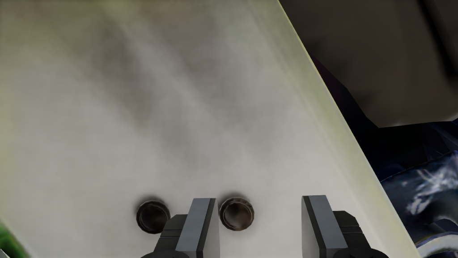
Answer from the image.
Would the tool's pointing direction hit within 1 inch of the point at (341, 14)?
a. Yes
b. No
b
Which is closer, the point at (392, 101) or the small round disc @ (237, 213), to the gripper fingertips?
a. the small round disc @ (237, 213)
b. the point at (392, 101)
a
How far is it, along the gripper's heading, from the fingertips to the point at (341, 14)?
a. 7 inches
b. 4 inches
a
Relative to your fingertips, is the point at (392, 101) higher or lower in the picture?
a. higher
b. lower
a
